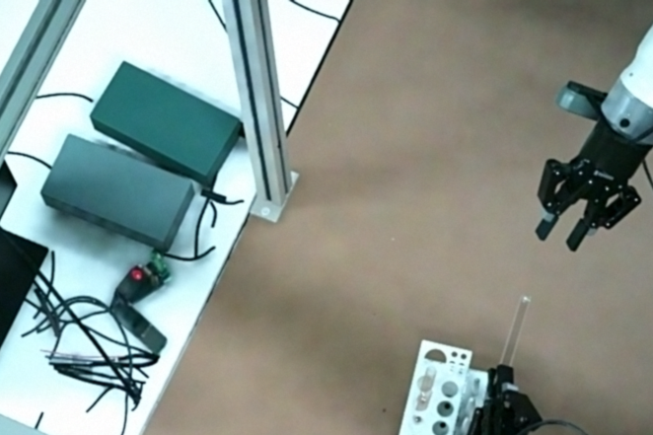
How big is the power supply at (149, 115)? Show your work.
Real size ≈ 20.6 cm
Opposite edges: (103, 92), (228, 155)
Size in pixels = √((228 − 103)² + (155 − 92)²) = 140 px
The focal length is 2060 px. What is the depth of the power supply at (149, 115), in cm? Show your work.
Depth = focal length × real size ÷ size in pixels = 2060 × 20.6 ÷ 140 = 303.1 cm
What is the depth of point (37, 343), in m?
2.989
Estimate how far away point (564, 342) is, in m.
2.951
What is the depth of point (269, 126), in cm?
269.4
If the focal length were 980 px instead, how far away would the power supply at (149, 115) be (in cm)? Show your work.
Depth = focal length × real size ÷ size in pixels = 980 × 20.6 ÷ 140 = 144.2 cm
